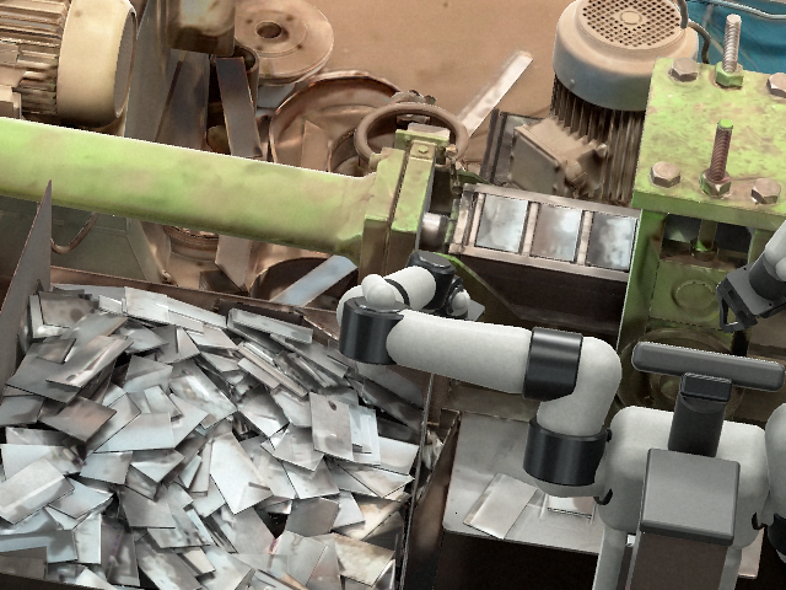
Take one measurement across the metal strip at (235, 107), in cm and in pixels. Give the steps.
Actual size ≈ 5.5 cm
Edge pixels: (223, 110), (252, 105)
Apparent size = √((252 - 223)² + (110 - 105)²) = 29 px
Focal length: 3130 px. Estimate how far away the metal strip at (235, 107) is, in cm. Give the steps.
Distance = focal length · actual size / apparent size = 3130 · 5.5 / 29 = 593.6 cm
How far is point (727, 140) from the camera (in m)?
4.094
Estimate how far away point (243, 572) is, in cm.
405.5
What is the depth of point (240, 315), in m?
4.353
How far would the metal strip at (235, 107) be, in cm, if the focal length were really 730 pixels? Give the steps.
Distance = focal length · actual size / apparent size = 730 · 5.5 / 29 = 138.4 cm
